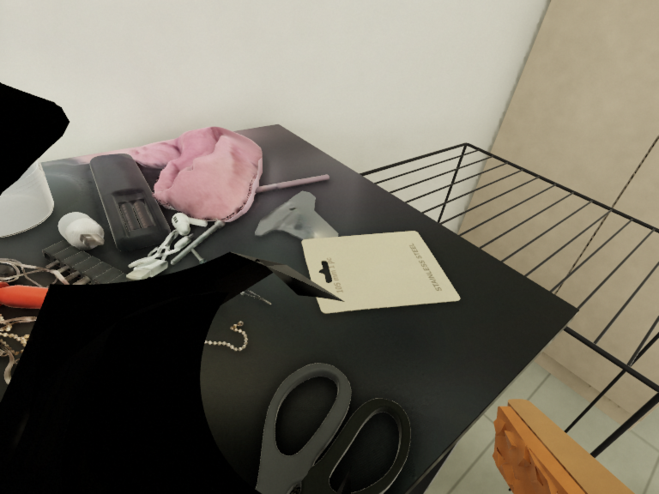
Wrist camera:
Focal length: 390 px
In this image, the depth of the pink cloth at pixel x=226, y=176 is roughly 38.6 centimetres.
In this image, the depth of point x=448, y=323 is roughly 31.3 centimetres.
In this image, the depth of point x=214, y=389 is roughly 24.2 centimetres.
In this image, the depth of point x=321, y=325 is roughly 29.5 centimetres.
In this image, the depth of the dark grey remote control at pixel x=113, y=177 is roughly 39.3 centimetres.
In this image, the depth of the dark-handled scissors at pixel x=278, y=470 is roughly 20.0 centimetres.
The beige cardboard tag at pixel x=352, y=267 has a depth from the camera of 34.9 centimetres.
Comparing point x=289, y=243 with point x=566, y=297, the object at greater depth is point x=566, y=297.
